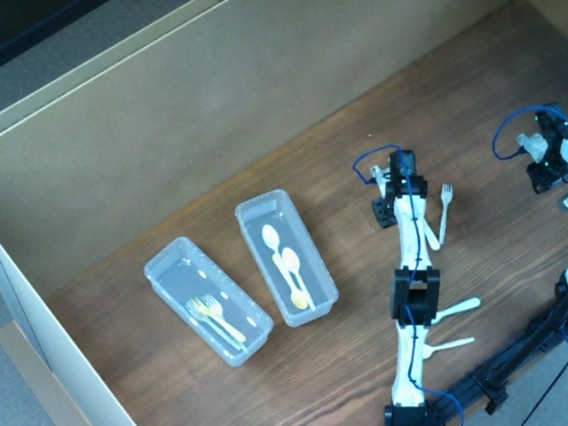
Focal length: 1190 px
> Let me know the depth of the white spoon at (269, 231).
2.90 m
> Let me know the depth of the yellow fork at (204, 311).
2.80 m
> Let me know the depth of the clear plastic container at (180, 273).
2.85 m
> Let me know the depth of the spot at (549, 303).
2.85 m
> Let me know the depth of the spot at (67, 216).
2.58 m
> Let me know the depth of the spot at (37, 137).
2.25 m
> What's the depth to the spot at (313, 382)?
2.75 m
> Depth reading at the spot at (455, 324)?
2.82 m
